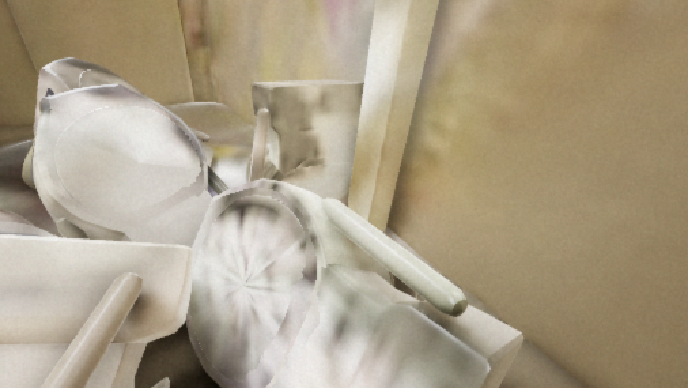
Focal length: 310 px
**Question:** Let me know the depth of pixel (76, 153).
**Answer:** 163 mm

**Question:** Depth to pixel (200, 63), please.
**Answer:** 514 mm

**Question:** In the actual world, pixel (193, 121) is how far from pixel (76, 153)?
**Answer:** 299 mm

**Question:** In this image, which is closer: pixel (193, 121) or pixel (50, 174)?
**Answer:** pixel (50, 174)

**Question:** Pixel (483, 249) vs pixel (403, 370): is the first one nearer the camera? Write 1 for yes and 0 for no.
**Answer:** 0

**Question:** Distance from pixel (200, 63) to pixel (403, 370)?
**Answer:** 572 mm

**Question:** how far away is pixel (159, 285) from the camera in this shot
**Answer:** 100 mm

